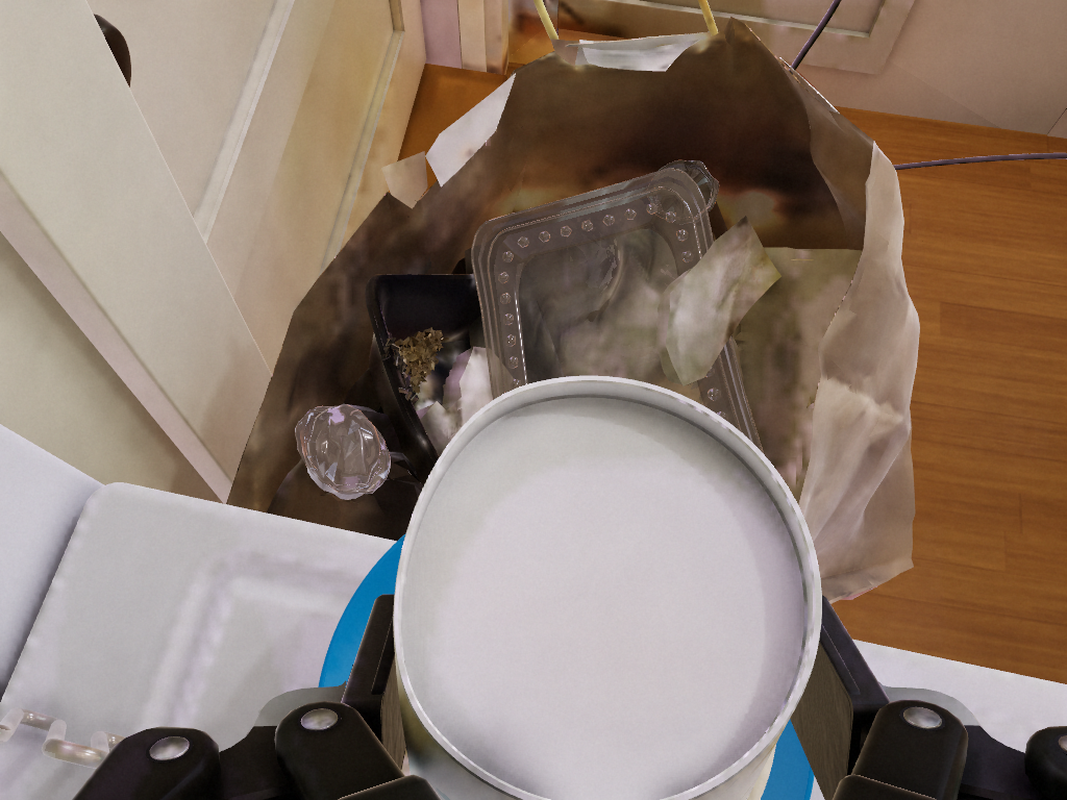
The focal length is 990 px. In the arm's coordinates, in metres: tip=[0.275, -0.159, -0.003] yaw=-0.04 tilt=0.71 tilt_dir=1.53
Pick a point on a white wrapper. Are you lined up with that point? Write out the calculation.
White wrapper: pixel (719, 293)
Where the gripper would land if lowered straight down: (592, 635)
Offset right in the picture: about 0.087 m
Offset up in the picture: about 0.232 m
Picture right, in the arm's axes = (cos(yaw), sin(yaw)) = (cos(-0.04), sin(-0.04)) = (0.999, -0.040)
Picture up, in the arm's axes = (-sin(yaw), cos(yaw)) = (0.040, 0.999)
Move = offset right * picture right + offset up * picture up = 0.087 * (0.999, -0.040) + 0.232 * (0.040, 0.999) = (0.096, 0.228) m
Target = tip + move = (0.275, -0.159) + (0.096, 0.228) = (0.371, 0.069) m
Length of the move = sqrt(0.096^2 + 0.228^2) = 0.247 m
Lined up (within 0.02 m)? 0.247 >= 0.02, so no
